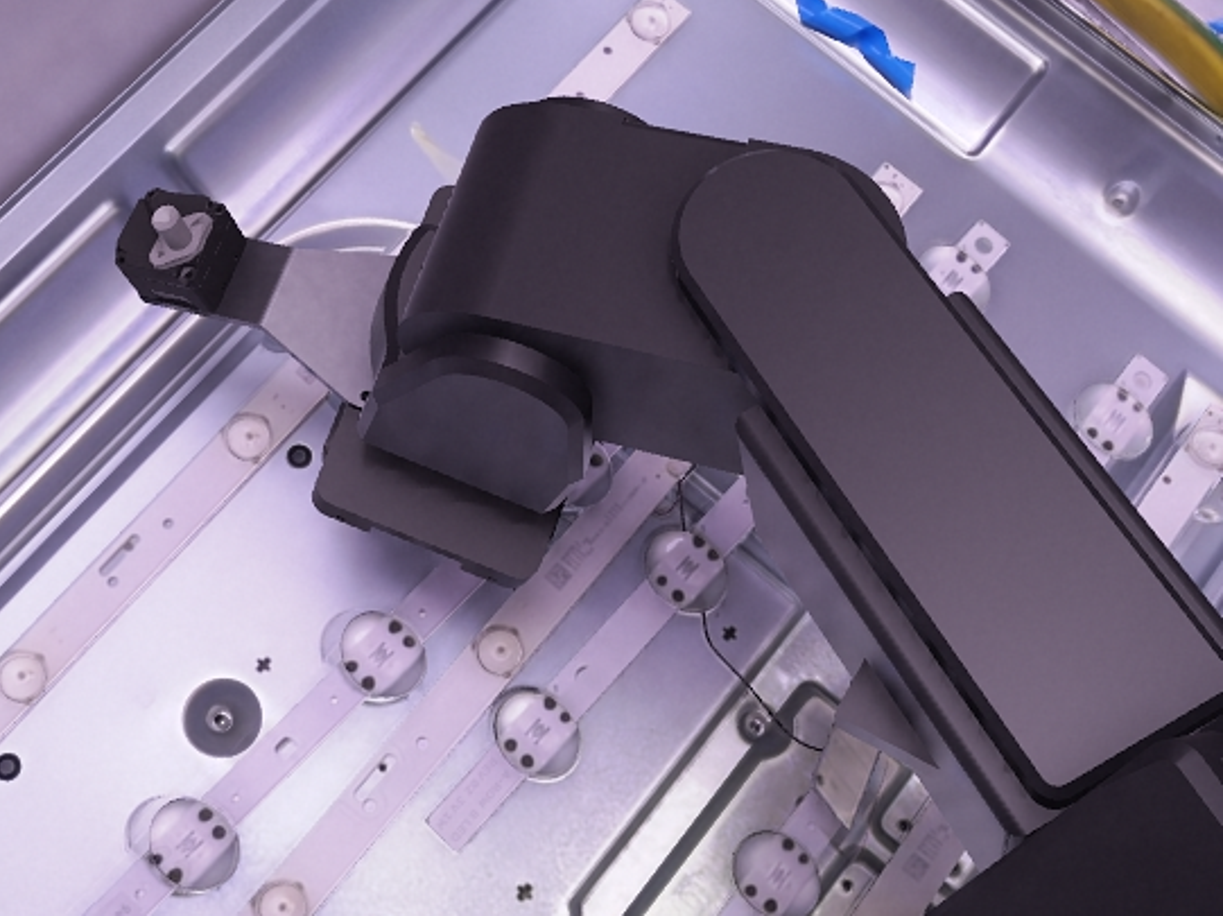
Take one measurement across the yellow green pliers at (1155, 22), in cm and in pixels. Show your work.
True size ≈ 2.3 cm
Opposite edges: (1137, 43), (1176, 0)
Apparent size = sqrt((1176 - 1137)^2 + (43 - 0)^2) = 58 px
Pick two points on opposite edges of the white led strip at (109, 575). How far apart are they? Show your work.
True size ≈ 1.8 cm
Opposite edges: (92, 559), (133, 597)
Apparent size = sqrt((133 - 92)^2 + (597 - 559)^2) = 56 px
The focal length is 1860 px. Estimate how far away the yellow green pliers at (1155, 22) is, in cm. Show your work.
Distance from the camera = focal length * true size / apparent size = 1860 * 2.3 / 58 = 73.8 cm
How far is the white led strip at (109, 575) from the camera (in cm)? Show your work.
Distance from the camera = focal length * true size / apparent size = 1860 * 1.8 / 56 = 59.8 cm
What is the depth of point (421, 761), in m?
0.582
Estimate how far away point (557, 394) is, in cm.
41.7
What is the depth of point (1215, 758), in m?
0.300
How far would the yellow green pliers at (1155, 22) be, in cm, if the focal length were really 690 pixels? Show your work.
Distance from the camera = focal length * true size / apparent size = 690 * 2.3 / 58 = 27.4 cm
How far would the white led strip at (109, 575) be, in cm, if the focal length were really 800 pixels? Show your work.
Distance from the camera = focal length * true size / apparent size = 800 * 1.8 / 56 = 25.7 cm
